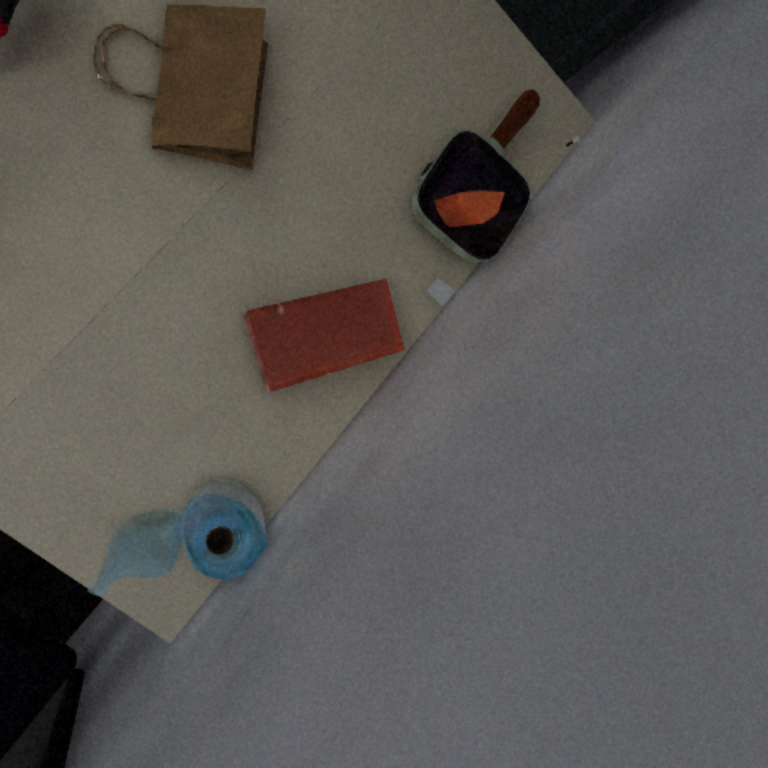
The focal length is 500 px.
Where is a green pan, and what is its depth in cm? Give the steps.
Pixel: (472, 168)
Opposite edges: (448, 140), (531, 195)
Apparent size = sqrt((531 - 448)^2 + (195 - 140)^2) = 100 px
True size ≈ 17.6 cm
Depth = focal length * true size / apparent size = 500 * 17.6 / 100 = 88.0 cm
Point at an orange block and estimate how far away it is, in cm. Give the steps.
Pixel: (458, 205)
Opposite edges: (438, 212), (500, 203)
Apparent size = sqrt((500 - 438)^2 + (212 - 203)^2) = 63 px
True size ≈ 10.0 cm
Depth = focal length * true size / apparent size = 500 * 10.0 / 63 = 79.4 cm
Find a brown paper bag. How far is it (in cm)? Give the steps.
Pixel: (205, 53)
Opposite edges: (167, 150), (186, 4)
Apparent size = sqrt((186 - 167)^2 + (150 - 4)^2) = 147 px
True size ≈ 20.7 cm
Depth = focal length * true size / apparent size = 500 * 20.7 / 147 = 70.4 cm
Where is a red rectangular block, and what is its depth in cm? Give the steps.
Pixel: (290, 335)
Opposite edges: (254, 352), (394, 312)
Apparent size = sqrt((394 - 254)^2 + (352 - 312)^2) = 146 px
True size ≈ 23.4 cm
Depth = focal length * true size / apparent size = 500 * 23.4 / 146 = 80.1 cm
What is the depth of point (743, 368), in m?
0.316
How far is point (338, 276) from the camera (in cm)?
83.0
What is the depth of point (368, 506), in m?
0.577
